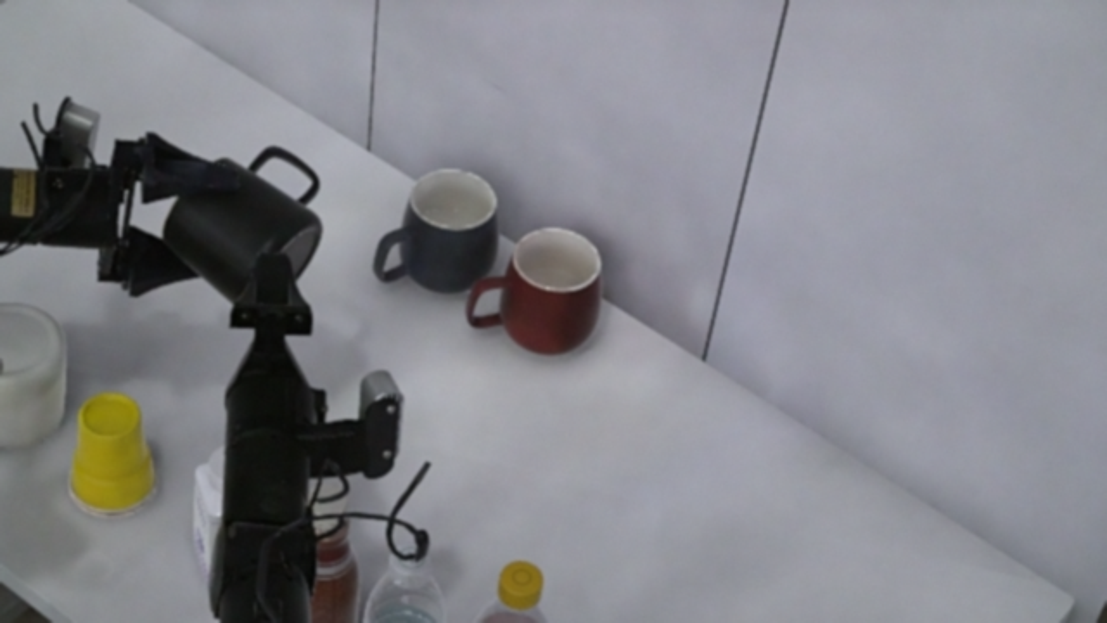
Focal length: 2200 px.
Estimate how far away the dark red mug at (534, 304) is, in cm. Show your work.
Actual size: about 11.3 cm
Edge pixels: (517, 346), (567, 230)
Size in the image = sqrt((567 - 517)^2 + (346 - 230)^2) = 126 px
Depth = focal length * actual size / size in the image = 2200 * 11.3 / 126 = 197.3 cm
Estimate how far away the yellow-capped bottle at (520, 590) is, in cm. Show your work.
Actual size: about 3.4 cm
Edge pixels: (520, 560), (520, 610)
Size in the image = 610 - 560 = 50 px
Depth = focal length * actual size / size in the image = 2200 * 3.4 / 50 = 149.6 cm
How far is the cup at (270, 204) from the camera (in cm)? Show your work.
Actual size: about 12.0 cm
Edge pixels: (200, 275), (309, 166)
Size in the image = sqrt((309 - 200)^2 + (275 - 166)^2) = 154 px
Depth = focal length * actual size / size in the image = 2200 * 12.0 / 154 = 171.4 cm
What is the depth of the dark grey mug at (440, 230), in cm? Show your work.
Actual size: about 11.3 cm
Edge pixels: (429, 290), (452, 169)
Size in the image = sqrt((452 - 429)^2 + (290 - 169)^2) = 123 px
Depth = focal length * actual size / size in the image = 2200 * 11.3 / 123 = 202.1 cm
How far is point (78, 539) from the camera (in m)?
1.792
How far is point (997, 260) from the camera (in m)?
1.715
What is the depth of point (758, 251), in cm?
188.2
